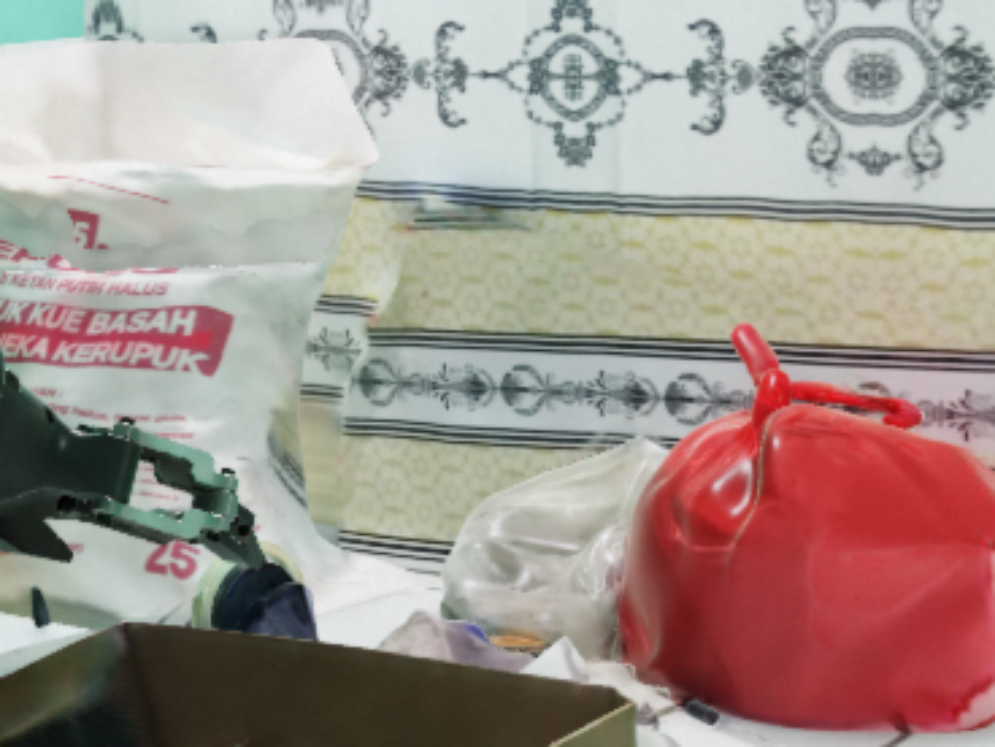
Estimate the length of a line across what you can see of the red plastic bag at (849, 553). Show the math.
True span ≈ 23.9 cm
Edges: (765, 725), (921, 408)
Apparent span = √((921 − 765)² + (725 − 408)²) = 353 px
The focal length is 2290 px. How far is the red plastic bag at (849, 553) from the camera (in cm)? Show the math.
Distance = focal length × true span / apparent span = 2290 × 23.9 / 353 = 155.0 cm
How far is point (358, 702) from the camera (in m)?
1.236
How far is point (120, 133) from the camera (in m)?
2.039
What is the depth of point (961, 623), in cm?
140.9
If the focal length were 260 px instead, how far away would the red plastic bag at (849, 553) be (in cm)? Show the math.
Distance = focal length × true span / apparent span = 260 × 23.9 / 353 = 17.6 cm
